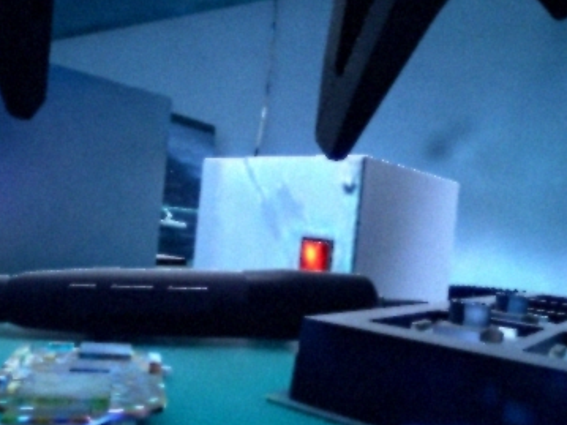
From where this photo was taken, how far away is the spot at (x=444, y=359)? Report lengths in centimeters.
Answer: In camera coordinates, the spot at (x=444, y=359) has a depth of 15.7 cm.
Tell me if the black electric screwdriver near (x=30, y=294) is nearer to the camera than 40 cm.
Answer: Yes
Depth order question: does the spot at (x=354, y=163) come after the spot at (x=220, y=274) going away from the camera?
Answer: Yes
